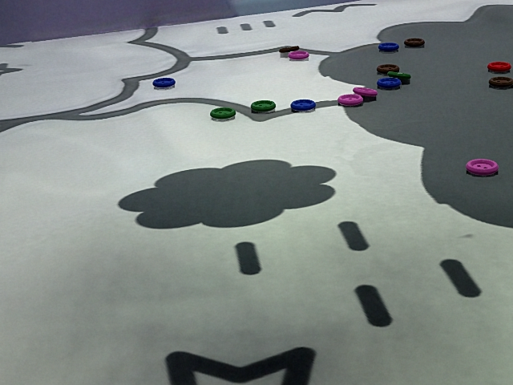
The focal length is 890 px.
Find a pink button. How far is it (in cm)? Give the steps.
Pixel: (341, 99)
Edges: (337, 99), (363, 99)
Size in the image = 363 − 337 = 26 px
Real size ≈ 1.1 cm
Distance = focal length × real size ÷ size in the image = 890 × 1.1 ÷ 26 = 37.7 cm
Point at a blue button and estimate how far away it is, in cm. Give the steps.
Pixel: (295, 104)
Edges: (290, 105), (315, 105)
Size in the image = 315 − 290 = 25 px
Real size ≈ 1.1 cm
Distance = focal length × real size ÷ size in the image = 890 × 1.1 ÷ 25 = 39.2 cm
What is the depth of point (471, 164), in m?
0.32
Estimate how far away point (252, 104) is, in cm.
39.6
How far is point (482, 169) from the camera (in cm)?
31.3
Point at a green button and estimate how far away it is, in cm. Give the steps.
Pixel: (258, 107)
Edges: (251, 106), (275, 106)
Size in the image = 275 − 251 = 24 px
Real size ≈ 1.1 cm
Distance = focal length × real size ÷ size in the image = 890 × 1.1 ÷ 24 = 40.8 cm
